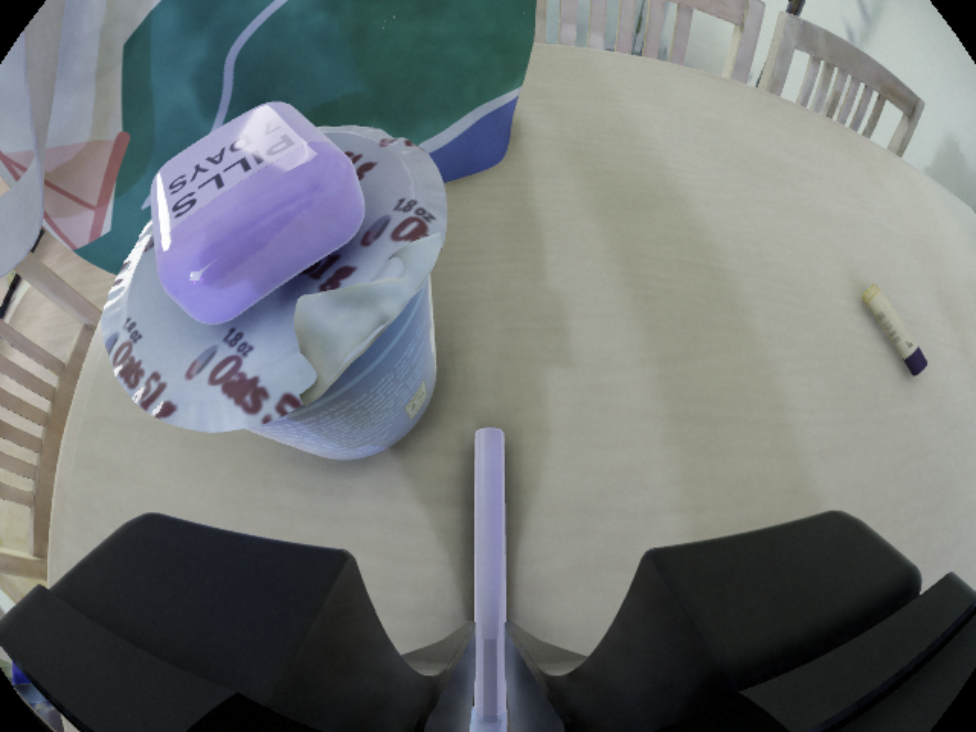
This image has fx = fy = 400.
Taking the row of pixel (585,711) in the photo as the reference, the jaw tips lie above it.
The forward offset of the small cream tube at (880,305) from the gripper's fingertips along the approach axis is 82 mm.
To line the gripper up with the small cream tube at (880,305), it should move 253 mm right and 108 mm up.
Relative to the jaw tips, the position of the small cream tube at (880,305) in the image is higher.
